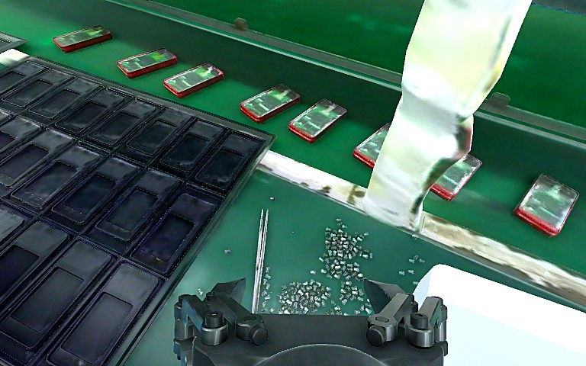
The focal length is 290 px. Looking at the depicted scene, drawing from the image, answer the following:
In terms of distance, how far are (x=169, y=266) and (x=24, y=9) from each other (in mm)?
960

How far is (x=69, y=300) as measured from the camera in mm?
325

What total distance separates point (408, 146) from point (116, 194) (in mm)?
401

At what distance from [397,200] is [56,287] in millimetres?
429

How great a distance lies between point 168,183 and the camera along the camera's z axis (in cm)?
43.4

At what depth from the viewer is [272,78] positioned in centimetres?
67.0

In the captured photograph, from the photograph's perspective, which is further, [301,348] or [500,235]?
[500,235]

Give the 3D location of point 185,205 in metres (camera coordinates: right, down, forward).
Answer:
(-0.152, 0.032, 0.411)

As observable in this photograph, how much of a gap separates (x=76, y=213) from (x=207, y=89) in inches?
13.93

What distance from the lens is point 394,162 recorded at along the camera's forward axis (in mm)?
334

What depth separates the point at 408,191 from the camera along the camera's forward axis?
1.181 ft

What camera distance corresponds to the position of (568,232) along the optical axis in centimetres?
45.0

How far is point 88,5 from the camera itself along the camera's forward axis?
0.854 metres

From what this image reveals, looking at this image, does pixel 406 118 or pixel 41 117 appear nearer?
pixel 406 118

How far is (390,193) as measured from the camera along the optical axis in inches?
14.93

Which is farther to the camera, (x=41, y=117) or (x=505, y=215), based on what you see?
(x=41, y=117)

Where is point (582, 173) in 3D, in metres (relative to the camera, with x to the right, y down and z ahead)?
(0.532, -0.018, 0.533)
